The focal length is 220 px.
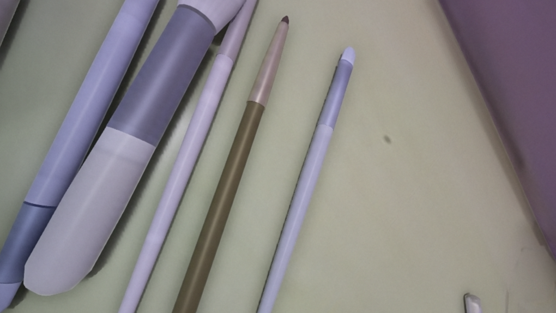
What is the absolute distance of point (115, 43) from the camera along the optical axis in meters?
0.069

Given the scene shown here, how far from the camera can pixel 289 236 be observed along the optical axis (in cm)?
8.9

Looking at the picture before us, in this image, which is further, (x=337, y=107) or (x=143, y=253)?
(x=337, y=107)

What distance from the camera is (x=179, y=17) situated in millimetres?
72

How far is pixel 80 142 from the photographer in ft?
0.213

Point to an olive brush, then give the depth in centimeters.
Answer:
(251, 112), 8.7 centimeters

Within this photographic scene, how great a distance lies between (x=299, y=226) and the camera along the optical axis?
3.59 inches

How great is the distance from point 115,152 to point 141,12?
0.159ft

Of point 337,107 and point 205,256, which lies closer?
point 205,256

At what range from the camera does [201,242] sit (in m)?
0.077

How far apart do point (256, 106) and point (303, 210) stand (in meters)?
0.047

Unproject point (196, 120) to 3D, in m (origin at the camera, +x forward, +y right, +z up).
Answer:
(0.079, -0.029, 0.013)

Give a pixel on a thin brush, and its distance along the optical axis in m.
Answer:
(221, 61), 0.083 m

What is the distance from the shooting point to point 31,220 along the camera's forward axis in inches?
2.33

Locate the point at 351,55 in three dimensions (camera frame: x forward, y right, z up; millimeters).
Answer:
(111, 37, 51)

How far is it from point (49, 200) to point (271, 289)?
7.6 cm

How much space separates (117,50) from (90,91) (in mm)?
15

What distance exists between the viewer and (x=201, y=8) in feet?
0.247
